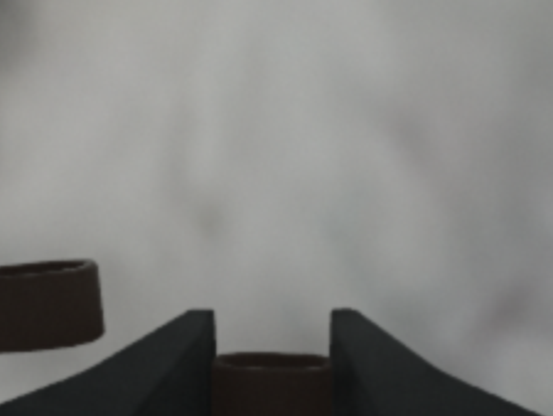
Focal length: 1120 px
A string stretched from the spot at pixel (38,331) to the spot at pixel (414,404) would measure 5.3 cm.
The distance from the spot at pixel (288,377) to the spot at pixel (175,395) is 2.7 cm.
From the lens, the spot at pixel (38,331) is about 11.8 cm away.
